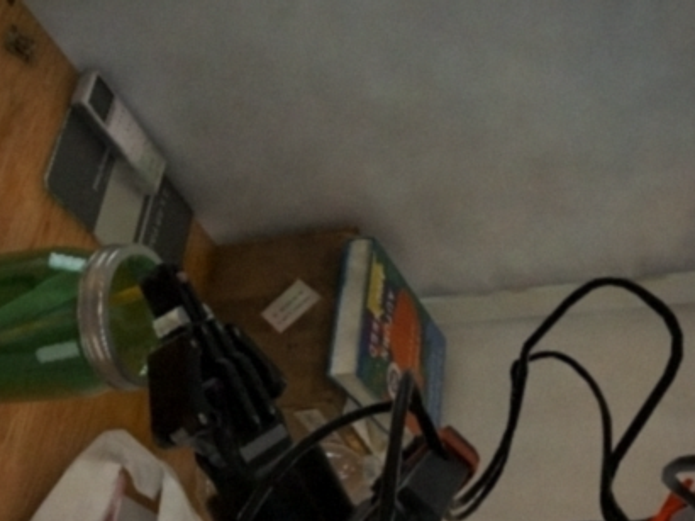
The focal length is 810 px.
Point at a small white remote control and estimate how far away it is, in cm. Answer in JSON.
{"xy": [126, 131], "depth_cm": 76.0}
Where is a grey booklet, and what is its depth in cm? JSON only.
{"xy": [117, 206], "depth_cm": 76.1}
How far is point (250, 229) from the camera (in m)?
0.921
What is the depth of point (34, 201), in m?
0.659
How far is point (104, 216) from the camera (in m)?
0.739
